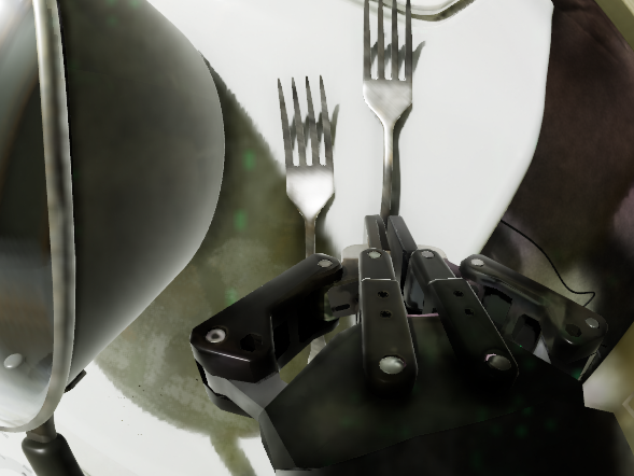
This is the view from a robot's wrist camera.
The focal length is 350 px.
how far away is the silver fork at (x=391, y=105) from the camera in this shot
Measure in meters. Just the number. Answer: 0.155
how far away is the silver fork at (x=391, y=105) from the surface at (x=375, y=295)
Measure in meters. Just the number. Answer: 0.101
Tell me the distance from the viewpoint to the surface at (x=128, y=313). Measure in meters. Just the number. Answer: 0.108
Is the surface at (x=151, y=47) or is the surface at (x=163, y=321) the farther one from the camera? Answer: surface at (x=163, y=321)
